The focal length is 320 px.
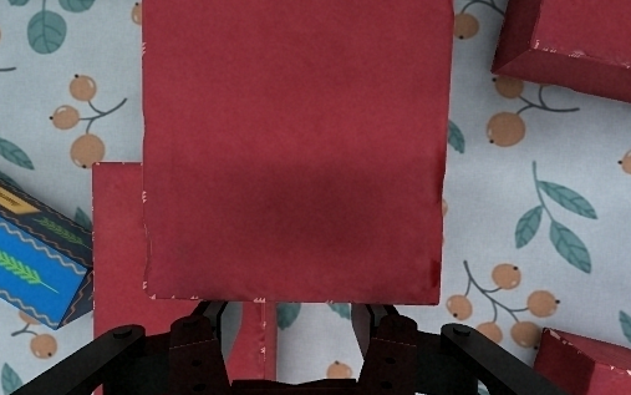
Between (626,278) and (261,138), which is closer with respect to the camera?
(261,138)

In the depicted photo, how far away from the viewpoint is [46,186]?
0.26 m

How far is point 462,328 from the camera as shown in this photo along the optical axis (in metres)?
0.10

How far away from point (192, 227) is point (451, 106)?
203mm

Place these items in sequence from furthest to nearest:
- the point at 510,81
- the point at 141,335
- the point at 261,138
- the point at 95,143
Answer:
the point at 95,143 > the point at 510,81 > the point at 261,138 > the point at 141,335

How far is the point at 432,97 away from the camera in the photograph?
115 millimetres

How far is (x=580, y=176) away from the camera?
234 mm

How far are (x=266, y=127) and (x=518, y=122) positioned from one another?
207 millimetres

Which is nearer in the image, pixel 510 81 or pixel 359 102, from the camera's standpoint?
pixel 359 102

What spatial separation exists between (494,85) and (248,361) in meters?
0.26

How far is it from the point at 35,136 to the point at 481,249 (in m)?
0.36

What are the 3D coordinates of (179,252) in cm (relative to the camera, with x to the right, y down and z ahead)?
(-5.1, 2.0, 12.1)

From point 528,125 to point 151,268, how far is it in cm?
26.0

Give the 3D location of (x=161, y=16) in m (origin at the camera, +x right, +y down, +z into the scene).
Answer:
(-0.056, -0.065, 0.113)

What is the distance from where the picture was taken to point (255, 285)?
12.1 centimetres

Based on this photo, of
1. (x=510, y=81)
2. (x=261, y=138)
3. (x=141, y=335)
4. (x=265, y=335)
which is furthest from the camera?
(x=510, y=81)

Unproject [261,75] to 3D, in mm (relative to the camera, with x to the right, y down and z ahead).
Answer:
(-19, -45, 114)

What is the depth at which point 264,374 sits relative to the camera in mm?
206

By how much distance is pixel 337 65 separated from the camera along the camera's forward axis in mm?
114

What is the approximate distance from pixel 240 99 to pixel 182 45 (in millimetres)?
28

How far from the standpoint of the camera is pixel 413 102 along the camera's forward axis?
0.378ft

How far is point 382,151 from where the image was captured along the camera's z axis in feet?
0.38
